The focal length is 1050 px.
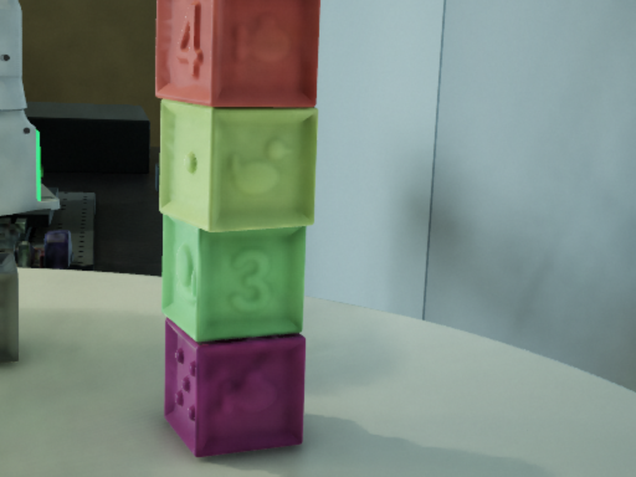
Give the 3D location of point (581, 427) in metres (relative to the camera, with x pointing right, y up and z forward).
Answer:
(0.137, -0.099, 0.544)

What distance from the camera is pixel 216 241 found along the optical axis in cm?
47.4

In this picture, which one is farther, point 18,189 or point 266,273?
point 18,189

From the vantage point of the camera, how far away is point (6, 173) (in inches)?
42.17

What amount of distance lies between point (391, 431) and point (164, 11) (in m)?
0.233

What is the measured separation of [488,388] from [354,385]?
7.8cm

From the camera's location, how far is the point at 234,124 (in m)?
0.451

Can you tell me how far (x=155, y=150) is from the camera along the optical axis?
207.4cm

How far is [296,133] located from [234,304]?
8.4cm

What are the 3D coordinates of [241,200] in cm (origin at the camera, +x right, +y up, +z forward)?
(-3.4, 1.7, 45.9)

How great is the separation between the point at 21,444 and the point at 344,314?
305 millimetres

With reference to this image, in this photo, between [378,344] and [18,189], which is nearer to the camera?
[378,344]

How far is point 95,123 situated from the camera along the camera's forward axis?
66.88 inches

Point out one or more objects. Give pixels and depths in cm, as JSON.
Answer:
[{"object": "magenta cube", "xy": [251, 405], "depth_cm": 48.9}, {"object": "yellow cube", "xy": [257, 180], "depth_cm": 45.9}]

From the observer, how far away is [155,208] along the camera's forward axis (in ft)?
4.624

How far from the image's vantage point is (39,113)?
5.737 feet

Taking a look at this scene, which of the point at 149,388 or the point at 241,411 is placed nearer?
the point at 241,411

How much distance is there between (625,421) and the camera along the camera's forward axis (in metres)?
0.556
